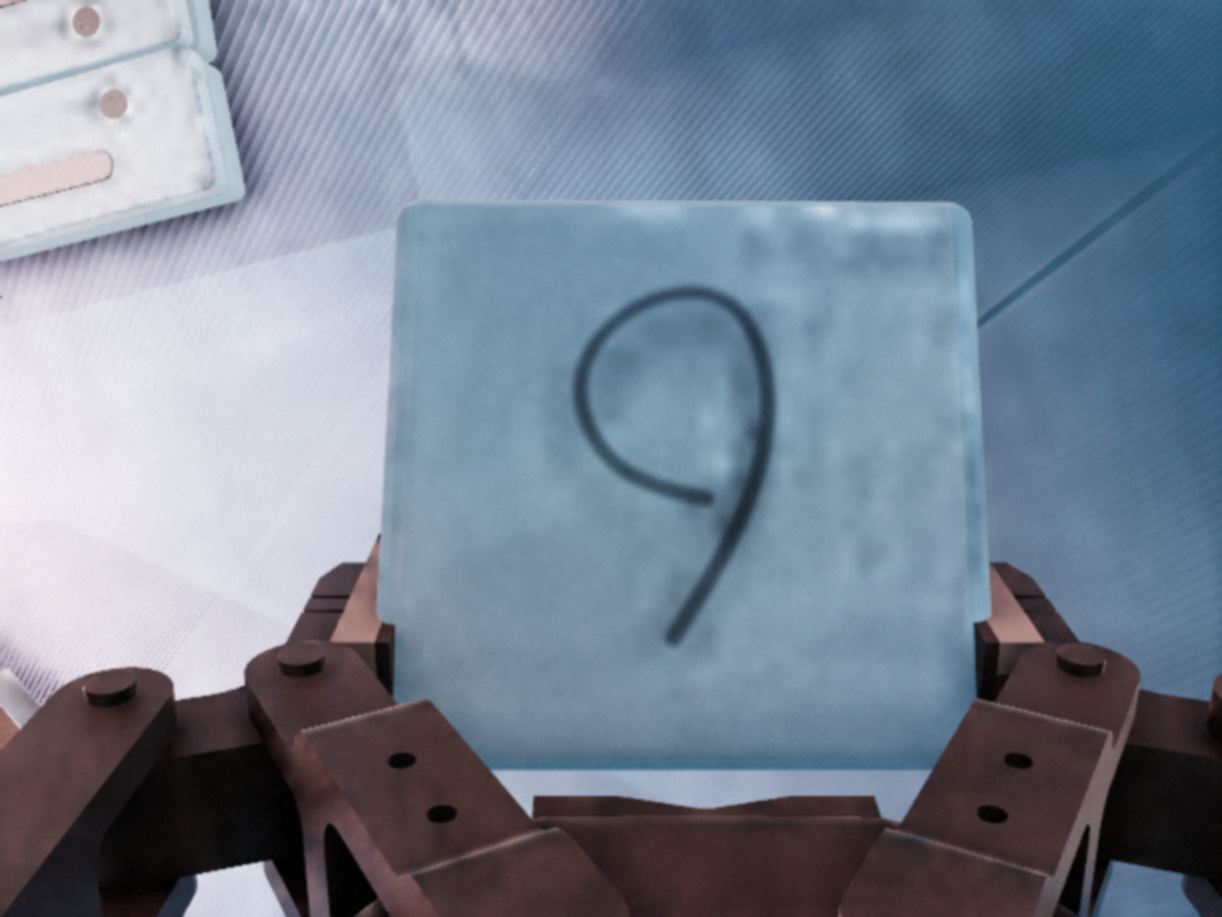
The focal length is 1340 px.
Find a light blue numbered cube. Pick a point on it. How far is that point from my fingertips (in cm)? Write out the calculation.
Where the fingertips would meet: at (671, 592), depth ≈ 18.6 cm
Light blue numbered cube: at (802, 551), depth ≈ 15.4 cm
Forward = object depth − fingertip depth = 15.4 − 18.6 = -3.2 cm
Right of the fingertips ≈ 1.4 cm
Down from the fingertips ≈ -0.8 cm
Straight-line distance = √(forward² + right² + down²) = √((-3.2)² + 1.4² + (-0.8)²) = 3.6 cm
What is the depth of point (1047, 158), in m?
0.257
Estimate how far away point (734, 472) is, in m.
0.155
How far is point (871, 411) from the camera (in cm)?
15.6
